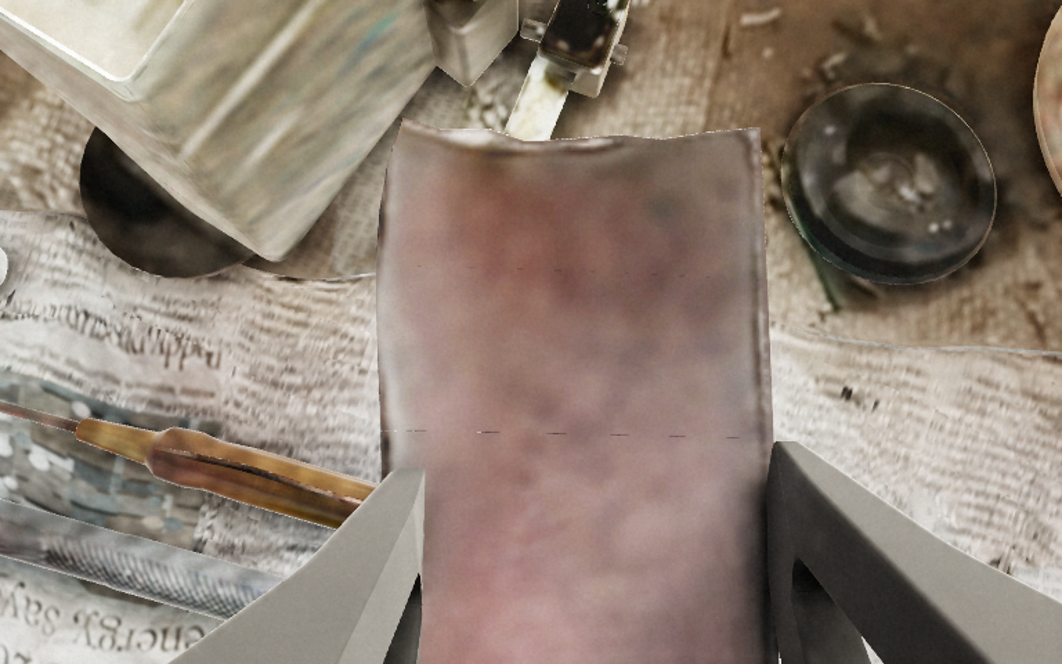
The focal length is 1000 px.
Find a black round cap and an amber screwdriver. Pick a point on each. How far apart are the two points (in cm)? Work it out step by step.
Black round cap: pixel (887, 212), depth: about 25.6 cm
Amber screwdriver: pixel (318, 495), depth: about 23.3 cm
Difference in the image plane: about 15.7 cm
Depth difference = 25.6 - 23.3 = 2.3 cm
Straight-line distance = sqrt(difference in the image plane^2 + depth difference^2) = sqrt(15.7^2 + 2.3^2) = 15.9 cm
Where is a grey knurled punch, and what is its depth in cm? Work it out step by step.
Pixel: (26, 530)
Opposite edges: (127, 593), (143, 538)
Size in the image = sqrt((143 - 127)^2 + (593 - 538)^2) = 57 px
Physical size: about 1.3 cm
Depth = focal length * physical size / size in the image = 1000 * 1.3 / 57 = 22.8 cm
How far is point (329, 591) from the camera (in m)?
0.085
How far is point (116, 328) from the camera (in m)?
0.253
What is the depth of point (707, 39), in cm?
26.4
